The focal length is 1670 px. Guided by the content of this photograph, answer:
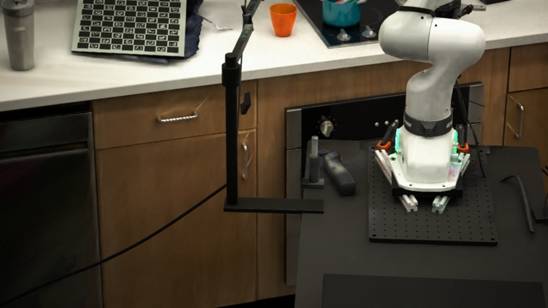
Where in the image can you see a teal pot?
(332, 10)

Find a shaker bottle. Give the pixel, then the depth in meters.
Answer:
[19,41], 4.502 meters

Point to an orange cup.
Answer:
(281, 27)

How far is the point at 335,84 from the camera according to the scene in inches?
184.50

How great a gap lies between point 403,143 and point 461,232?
0.922ft

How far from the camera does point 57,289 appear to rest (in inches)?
185.53

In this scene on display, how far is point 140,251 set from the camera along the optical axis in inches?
187.26

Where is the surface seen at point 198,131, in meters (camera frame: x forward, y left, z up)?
(4.625, 0.210, 0.061)

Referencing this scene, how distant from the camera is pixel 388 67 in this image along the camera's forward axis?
4.71 meters

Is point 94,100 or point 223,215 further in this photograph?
point 223,215

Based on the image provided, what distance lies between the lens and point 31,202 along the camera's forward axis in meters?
4.56

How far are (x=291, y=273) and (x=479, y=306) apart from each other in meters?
1.41

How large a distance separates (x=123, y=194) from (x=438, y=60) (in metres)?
1.10

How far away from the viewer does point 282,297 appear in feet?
16.68

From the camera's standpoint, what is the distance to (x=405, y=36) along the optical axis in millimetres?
3985

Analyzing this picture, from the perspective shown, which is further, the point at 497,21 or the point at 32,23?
the point at 497,21

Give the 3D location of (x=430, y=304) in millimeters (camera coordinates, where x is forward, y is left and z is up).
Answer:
(3567, -335, -321)

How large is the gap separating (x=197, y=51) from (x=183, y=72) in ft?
0.45

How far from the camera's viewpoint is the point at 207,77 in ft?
14.89
